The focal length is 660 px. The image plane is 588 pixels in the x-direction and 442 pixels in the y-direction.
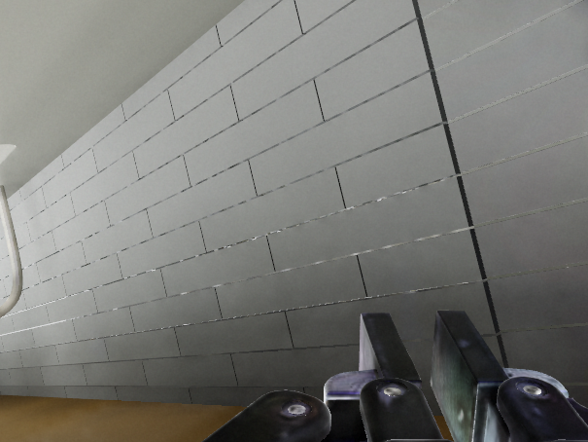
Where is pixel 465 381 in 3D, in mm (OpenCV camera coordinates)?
(36, 34, 141)

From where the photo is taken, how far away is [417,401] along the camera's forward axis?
0.387 feet

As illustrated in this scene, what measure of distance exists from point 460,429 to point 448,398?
0.011 meters

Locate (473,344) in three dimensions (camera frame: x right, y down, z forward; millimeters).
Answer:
(40, 28, 149)

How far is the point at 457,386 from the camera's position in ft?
0.482

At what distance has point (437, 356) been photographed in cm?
16.5

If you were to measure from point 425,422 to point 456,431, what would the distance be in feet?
0.132

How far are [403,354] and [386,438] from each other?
0.038 metres

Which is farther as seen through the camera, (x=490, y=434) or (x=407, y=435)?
(x=490, y=434)

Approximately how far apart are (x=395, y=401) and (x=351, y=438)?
10mm

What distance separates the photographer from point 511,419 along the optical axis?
116mm

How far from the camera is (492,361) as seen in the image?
0.141 m

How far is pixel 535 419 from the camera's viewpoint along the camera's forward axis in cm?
11.3

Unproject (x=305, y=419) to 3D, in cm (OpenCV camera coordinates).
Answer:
(0.2, 3.4, 11.2)

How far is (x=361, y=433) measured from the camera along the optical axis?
0.118m

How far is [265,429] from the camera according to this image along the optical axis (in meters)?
0.109

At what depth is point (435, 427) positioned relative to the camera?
0.110 metres

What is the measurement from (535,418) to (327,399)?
0.131ft

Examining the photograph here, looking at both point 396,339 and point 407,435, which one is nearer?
point 407,435

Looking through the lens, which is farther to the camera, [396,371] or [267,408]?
[396,371]
